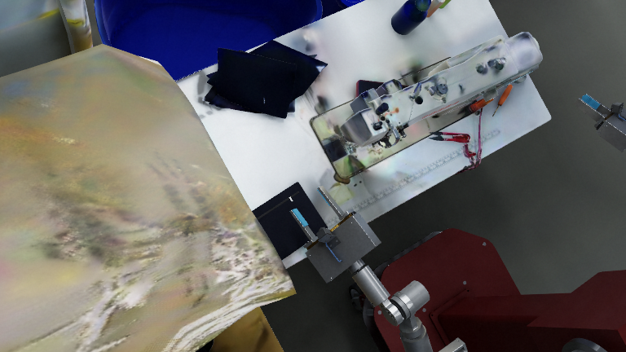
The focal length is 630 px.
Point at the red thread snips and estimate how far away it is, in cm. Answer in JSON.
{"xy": [458, 135], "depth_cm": 171.7}
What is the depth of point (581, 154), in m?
2.739
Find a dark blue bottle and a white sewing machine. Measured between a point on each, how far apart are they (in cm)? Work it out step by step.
Dark blue bottle: pixel (402, 24), depth ~ 168.1 cm
White sewing machine: pixel (434, 97), depth ~ 146.6 cm
Offset in the image plane ~ 22.5 cm
Depth offset = 168.1 - 146.6 = 21.5 cm
Total distance = sqrt(offset in the image plane**2 + depth offset**2) = sqrt(22.5**2 + 21.5**2) = 31.1 cm
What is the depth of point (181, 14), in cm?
196.9
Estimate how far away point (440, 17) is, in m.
1.782
